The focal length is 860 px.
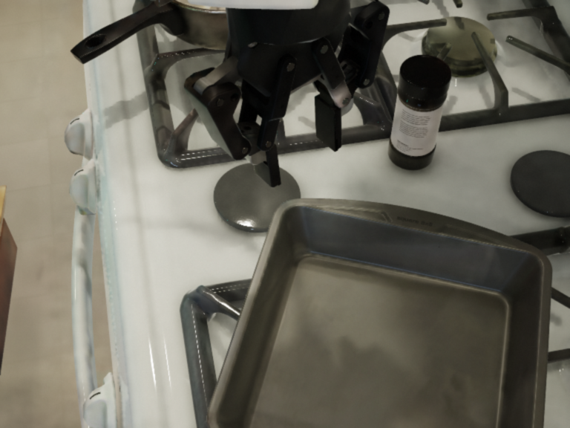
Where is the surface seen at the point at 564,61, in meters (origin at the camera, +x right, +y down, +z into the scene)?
(0.286, -0.156, 0.877)

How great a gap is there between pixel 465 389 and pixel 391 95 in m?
0.342

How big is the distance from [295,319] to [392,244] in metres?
0.100

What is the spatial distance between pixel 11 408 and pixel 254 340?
3.853ft

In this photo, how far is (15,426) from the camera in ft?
5.340

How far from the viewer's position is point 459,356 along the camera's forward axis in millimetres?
654

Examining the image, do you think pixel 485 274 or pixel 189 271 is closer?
pixel 485 274

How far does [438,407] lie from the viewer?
627 millimetres

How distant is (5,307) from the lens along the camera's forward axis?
89.5 centimetres

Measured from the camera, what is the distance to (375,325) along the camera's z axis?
2.200 feet

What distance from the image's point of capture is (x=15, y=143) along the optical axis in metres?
2.086

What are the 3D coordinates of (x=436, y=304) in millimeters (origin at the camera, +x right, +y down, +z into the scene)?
(121, 72, 683)

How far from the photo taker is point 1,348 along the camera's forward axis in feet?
2.855

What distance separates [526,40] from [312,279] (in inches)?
17.99

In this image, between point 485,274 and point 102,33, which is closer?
point 485,274

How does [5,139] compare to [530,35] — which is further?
[5,139]

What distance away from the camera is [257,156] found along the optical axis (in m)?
0.550
